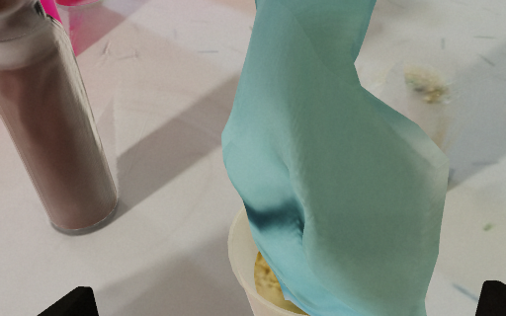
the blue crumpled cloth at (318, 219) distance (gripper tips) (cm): 3.1
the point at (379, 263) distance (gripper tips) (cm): 3.1
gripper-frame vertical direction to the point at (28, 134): down
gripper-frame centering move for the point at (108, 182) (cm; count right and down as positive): (-14.0, 15.9)
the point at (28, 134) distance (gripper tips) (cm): 31.8
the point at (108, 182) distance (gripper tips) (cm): 35.9
